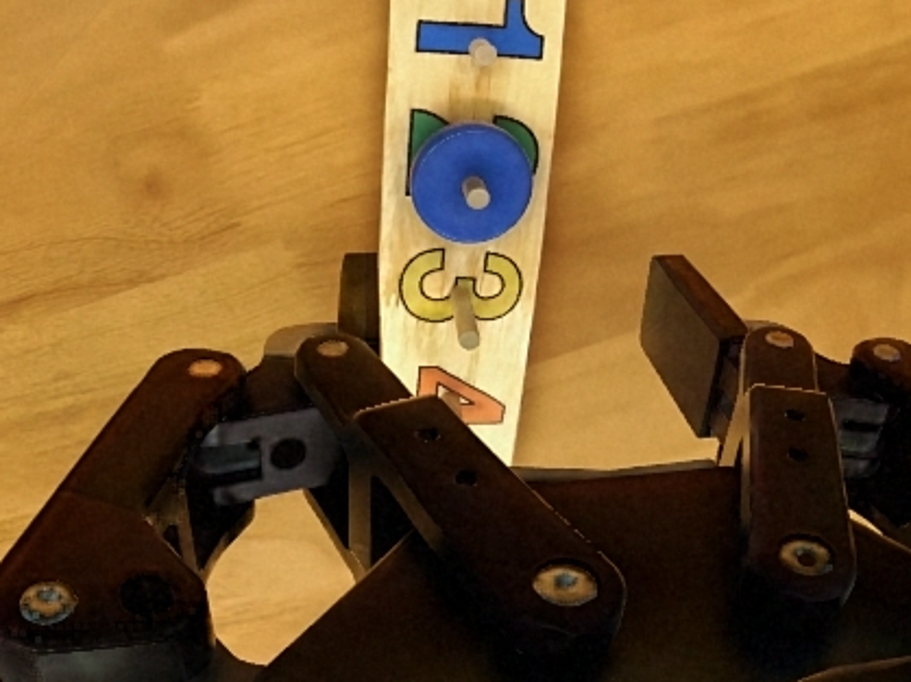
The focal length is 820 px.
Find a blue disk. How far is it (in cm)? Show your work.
Position in the image: (513, 175)
Opposite edges: (427, 138), (514, 225)
Span in pixels = sqrt((514 - 427)^2 + (225 - 138)^2) = 123 px
True span ≈ 3.8 cm
Depth = focal length * true span / span in pixels = 820 * 3.8 / 123 = 25.3 cm
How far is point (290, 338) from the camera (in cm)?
13.3
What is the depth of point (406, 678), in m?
0.066
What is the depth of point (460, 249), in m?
0.267
